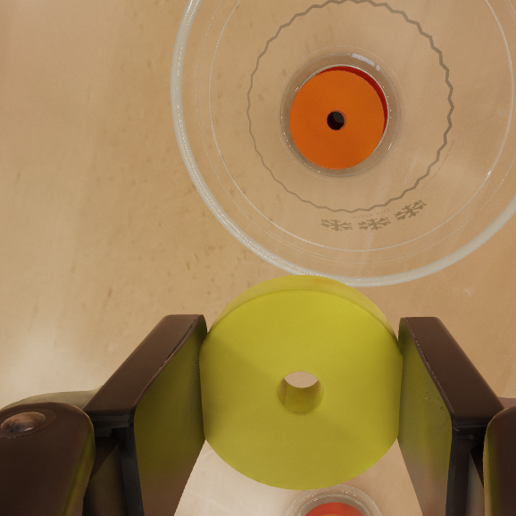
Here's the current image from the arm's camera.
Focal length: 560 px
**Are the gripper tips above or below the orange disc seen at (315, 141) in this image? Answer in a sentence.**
In the image, the gripper tips are below the orange disc seen at (315, 141).

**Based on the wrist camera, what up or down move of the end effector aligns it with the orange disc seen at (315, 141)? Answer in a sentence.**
In gripper coordinates, the vertical delta from the gripper's pointing axis to the orange disc seen at (315, 141) is 38 mm up.

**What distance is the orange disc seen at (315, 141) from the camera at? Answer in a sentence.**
The distance between the lens and the orange disc seen at (315, 141) is 219 mm.

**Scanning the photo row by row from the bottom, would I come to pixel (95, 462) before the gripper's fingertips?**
Yes.

